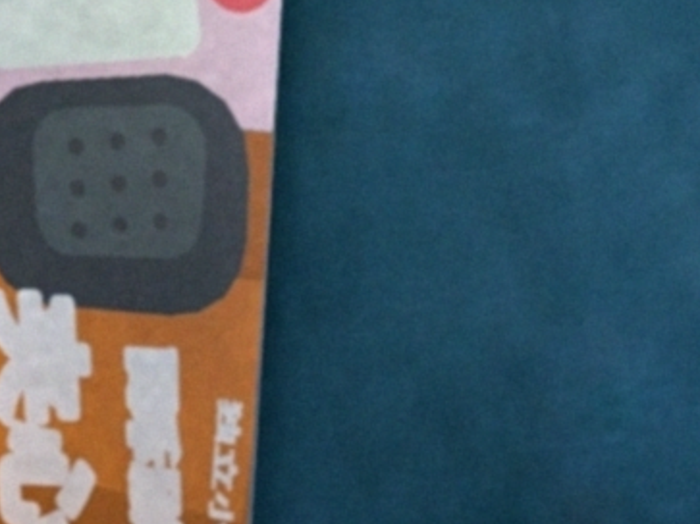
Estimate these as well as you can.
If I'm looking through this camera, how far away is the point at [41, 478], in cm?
20.8 cm.
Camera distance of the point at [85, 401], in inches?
8.1 in.
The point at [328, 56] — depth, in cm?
24.4 cm.
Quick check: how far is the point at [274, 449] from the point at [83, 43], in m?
0.102 m.
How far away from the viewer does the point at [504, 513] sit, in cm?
25.9 cm.
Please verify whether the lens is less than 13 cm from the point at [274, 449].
No.
